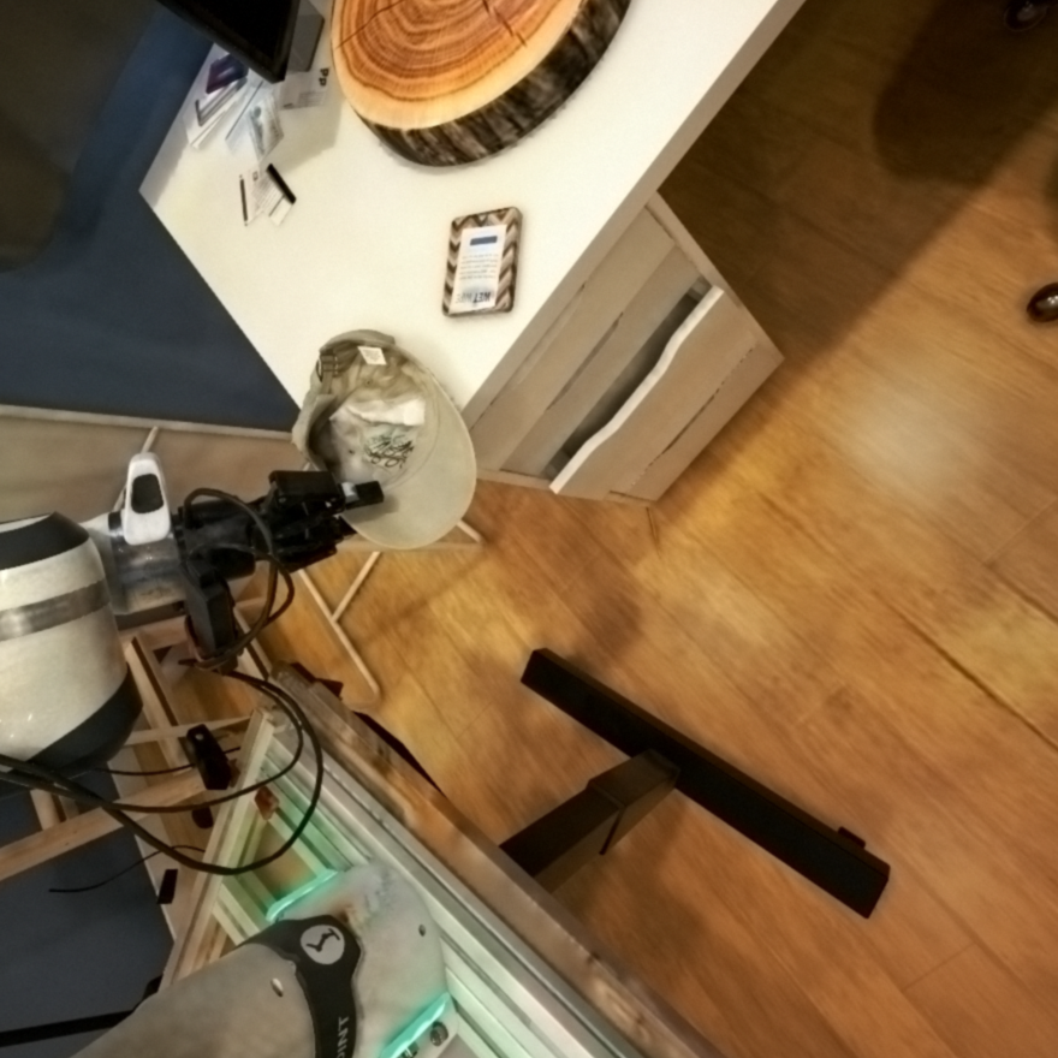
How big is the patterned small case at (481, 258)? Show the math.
Physical size ~ 10.5 cm
Endpoints: (476, 316), (487, 211)
Size in pixels = sqrt((487 - 476)**2 + (316 - 211)**2) = 106 px
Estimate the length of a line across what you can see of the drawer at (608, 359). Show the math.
Physical size ~ 32.3 cm
Endpoints: (520, 472), (688, 258)
Size in pixels = sqrt((688 - 520)**2 + (472 - 258)**2) = 272 px
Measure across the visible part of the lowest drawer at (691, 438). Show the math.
Physical size ~ 32.4 cm
Endpoints: (640, 497), (768, 353)
Size in pixels = sqrt((768 - 640)**2 + (497 - 353)**2) = 193 px
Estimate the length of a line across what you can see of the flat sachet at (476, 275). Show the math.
Physical size ~ 8.3 cm
Endpoints: (471, 309), (484, 227)
Size in pixels = sqrt((484 - 471)**2 + (309 - 227)**2) = 83 px
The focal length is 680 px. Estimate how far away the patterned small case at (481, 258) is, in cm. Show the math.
Distance = focal length * physical size / size in pixels = 680 * 10.5 / 106 = 67.4 cm
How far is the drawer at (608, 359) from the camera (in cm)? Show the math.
Distance = focal length * physical size / size in pixels = 680 * 32.3 / 272 = 80.7 cm
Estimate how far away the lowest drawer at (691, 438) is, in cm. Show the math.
Distance = focal length * physical size / size in pixels = 680 * 32.4 / 193 = 114.2 cm
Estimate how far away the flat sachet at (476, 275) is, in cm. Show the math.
Distance = focal length * physical size / size in pixels = 680 * 8.3 / 83 = 68.0 cm
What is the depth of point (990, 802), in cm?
100.6
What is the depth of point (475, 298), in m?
0.672
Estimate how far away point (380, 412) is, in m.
0.702
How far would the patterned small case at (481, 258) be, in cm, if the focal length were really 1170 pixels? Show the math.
Distance = focal length * physical size / size in pixels = 1170 * 10.5 / 106 = 115.9 cm
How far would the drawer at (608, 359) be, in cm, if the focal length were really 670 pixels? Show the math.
Distance = focal length * physical size / size in pixels = 670 * 32.3 / 272 = 79.6 cm
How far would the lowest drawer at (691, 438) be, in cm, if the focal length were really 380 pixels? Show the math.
Distance = focal length * physical size / size in pixels = 380 * 32.4 / 193 = 63.8 cm
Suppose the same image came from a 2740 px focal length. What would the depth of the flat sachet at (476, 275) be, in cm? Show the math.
Distance = focal length * physical size / size in pixels = 2740 * 8.3 / 83 = 274.0 cm
